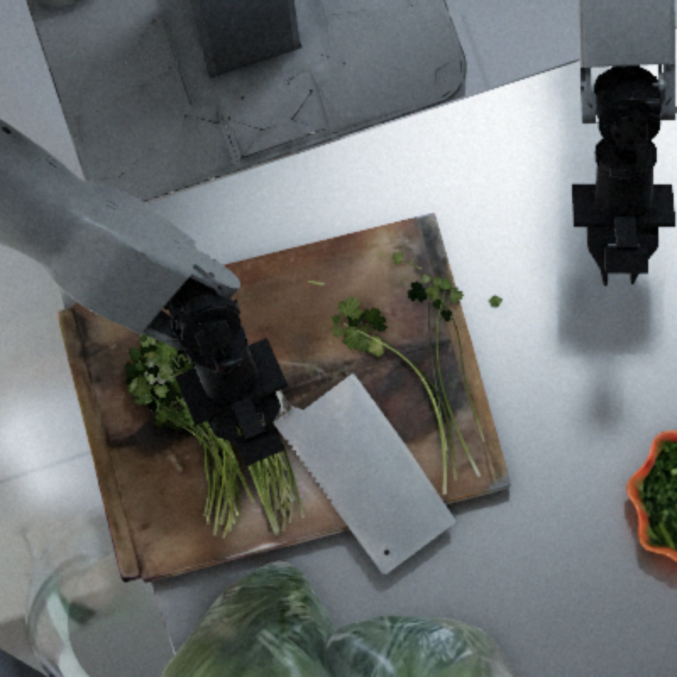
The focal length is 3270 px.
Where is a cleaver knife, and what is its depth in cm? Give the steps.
Position in the image: (385, 498)
Edge pixels: (315, 401), (421, 547)
Size in the image = sqrt((421 - 315)**2 + (547 - 401)**2) = 180 px
Real size ~ 19.0 cm
Distance = focal length * real size / size in the image = 3270 * 19.0 / 180 = 345.2 cm
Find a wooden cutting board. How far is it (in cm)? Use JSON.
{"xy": [310, 359], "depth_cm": 346.6}
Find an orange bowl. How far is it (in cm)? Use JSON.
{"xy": [637, 491], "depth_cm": 341.3}
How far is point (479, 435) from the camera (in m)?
3.436
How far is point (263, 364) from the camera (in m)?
3.316
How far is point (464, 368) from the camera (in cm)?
345.0
